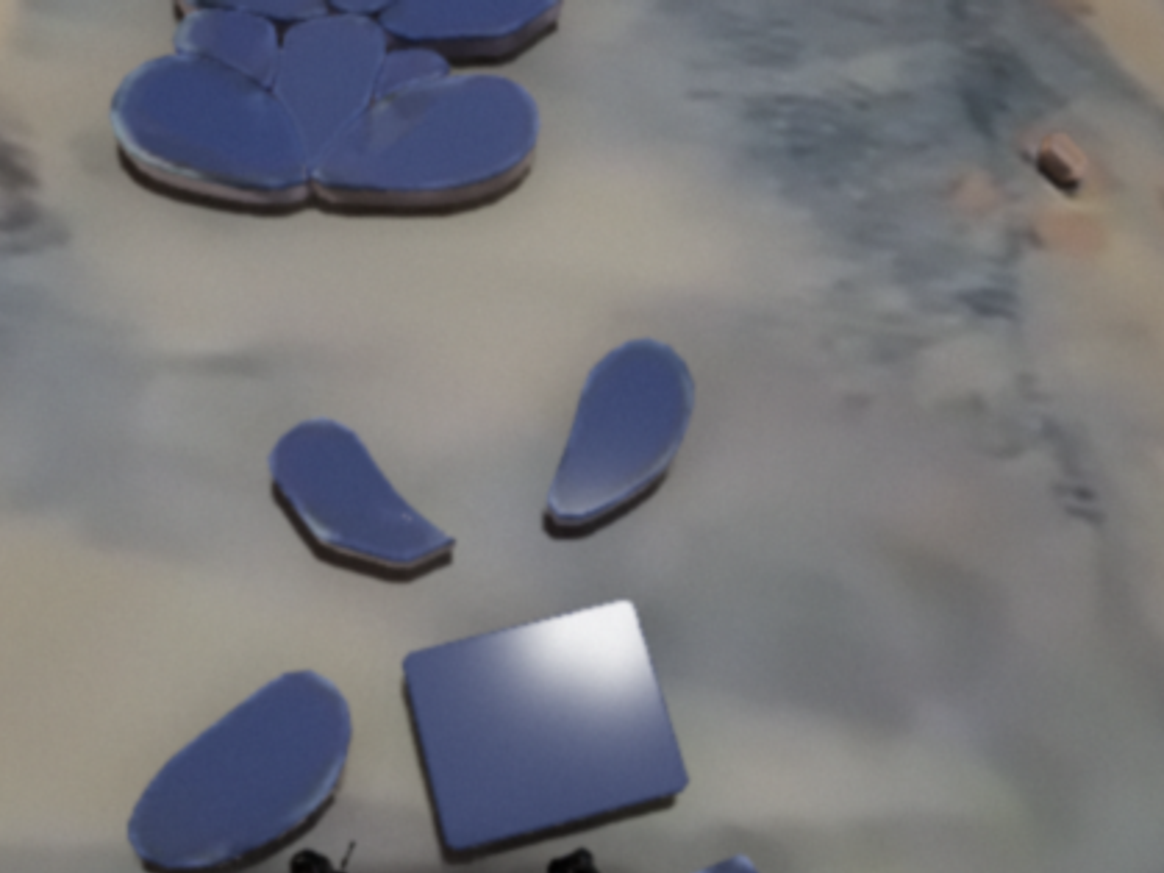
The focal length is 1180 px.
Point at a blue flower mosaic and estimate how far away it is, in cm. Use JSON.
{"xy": [343, 51], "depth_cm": 12.7}
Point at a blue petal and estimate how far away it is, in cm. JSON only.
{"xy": [659, 398], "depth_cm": 11.4}
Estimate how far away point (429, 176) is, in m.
0.122
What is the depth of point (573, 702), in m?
0.105
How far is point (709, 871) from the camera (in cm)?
10.1
